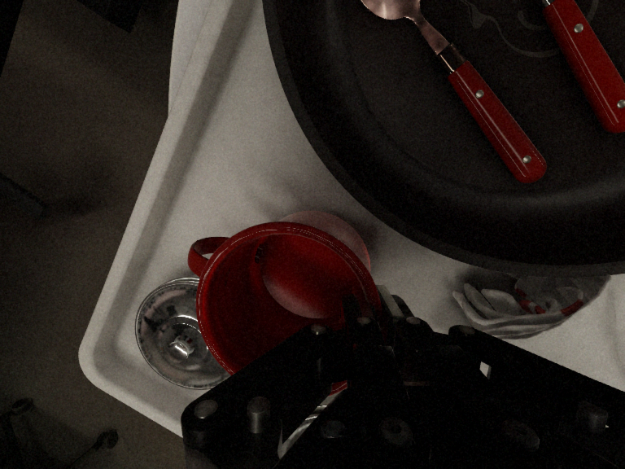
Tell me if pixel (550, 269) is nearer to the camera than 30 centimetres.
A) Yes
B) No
A)

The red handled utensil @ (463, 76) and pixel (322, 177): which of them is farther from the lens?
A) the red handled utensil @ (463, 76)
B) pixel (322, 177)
B)

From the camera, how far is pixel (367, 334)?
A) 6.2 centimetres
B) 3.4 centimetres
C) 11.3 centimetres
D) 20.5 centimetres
C)

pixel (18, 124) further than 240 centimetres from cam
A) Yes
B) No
B)

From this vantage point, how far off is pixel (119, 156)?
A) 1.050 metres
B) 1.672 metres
A)

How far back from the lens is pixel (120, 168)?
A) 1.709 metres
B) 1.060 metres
B)

